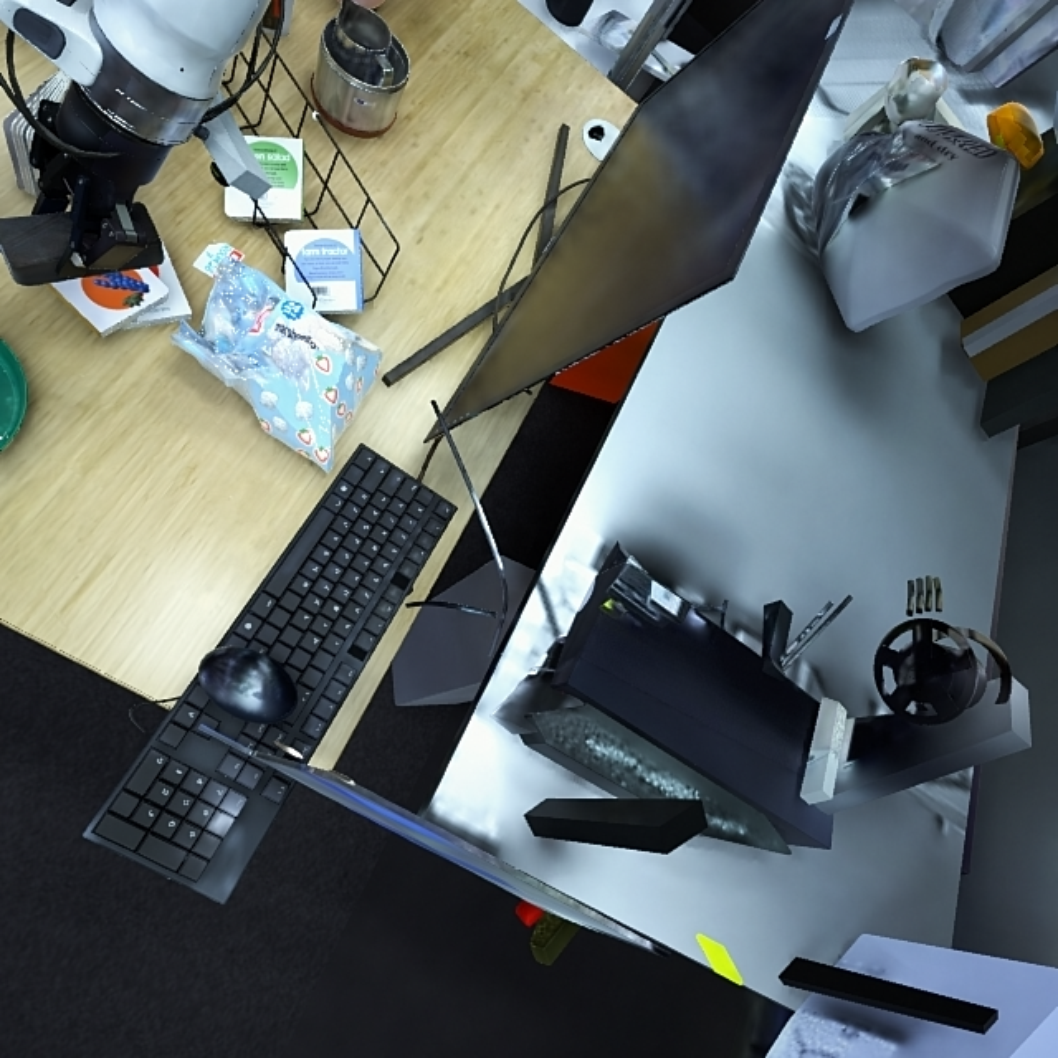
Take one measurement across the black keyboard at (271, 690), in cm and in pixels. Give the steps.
Actual span ≈ 43.4 cm
Endpoints: (152, 870), (414, 477)
Apparent span = sqrt((414 - 152)^2 + (870 - 477)^2) = 472 px
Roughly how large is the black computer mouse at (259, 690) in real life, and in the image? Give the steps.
Actual span ≈ 9.4 cm
Endpoints: (200, 661), (295, 709)
Apparent span = sqrt((295 - 200)^2 + (709 - 661)^2) = 106 px
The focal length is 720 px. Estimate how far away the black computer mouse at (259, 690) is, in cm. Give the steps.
Depth = focal length * actual span / apparent span = 720 * 9.4 / 106 = 63.8 cm
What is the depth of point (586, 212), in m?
0.95
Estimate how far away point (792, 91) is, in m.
0.63
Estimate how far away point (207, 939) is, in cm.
127.6
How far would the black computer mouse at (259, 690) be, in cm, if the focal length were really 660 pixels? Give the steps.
Depth = focal length * actual span / apparent span = 660 * 9.4 / 106 = 58.5 cm
